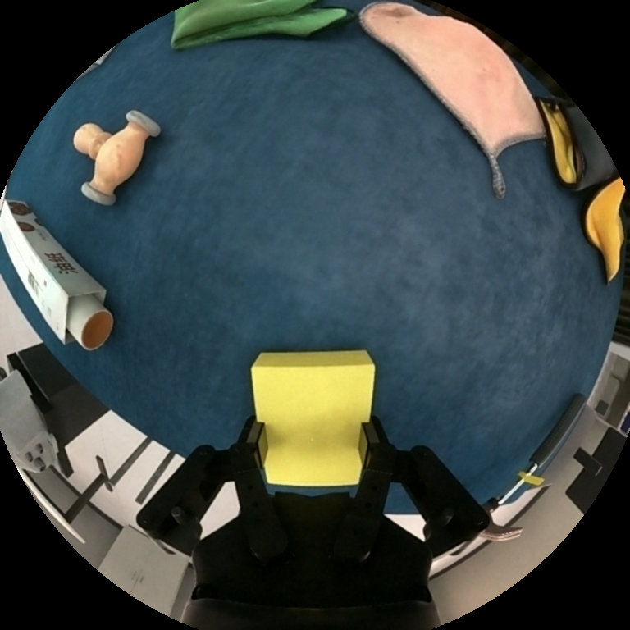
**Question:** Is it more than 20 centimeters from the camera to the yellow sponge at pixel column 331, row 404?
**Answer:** nope

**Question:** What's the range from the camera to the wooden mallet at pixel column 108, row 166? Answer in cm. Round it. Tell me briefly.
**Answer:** 9 centimeters or so.

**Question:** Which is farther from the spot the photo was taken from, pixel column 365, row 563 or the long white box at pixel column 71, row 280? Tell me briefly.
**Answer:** The long white box at pixel column 71, row 280.

